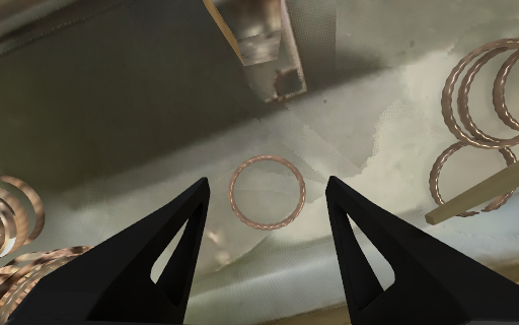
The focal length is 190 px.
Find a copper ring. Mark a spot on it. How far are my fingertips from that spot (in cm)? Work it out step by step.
Where the fingertips would meet: at (267, 183), depth ≈ 11.8 cm
Copper ring: at (285, 161), depth ≈ 13.1 cm
Forward = object depth − fingertip depth = 13.1 − 11.8 = 1.3 cm
Right of the fingertips ≈ 1.3 cm
Down from the fingertips ≈ -1.3 cm
Distance = √(forward² + right² + down²) = √(1.3² + 1.3² + (-1.3)²) = 2.3 cm
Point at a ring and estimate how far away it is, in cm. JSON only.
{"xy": [472, 129], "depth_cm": 12.0}
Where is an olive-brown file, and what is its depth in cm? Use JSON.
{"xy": [501, 185], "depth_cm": 5.3}
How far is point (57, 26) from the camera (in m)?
0.131
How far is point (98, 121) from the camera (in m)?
0.140
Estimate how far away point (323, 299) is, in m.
0.119
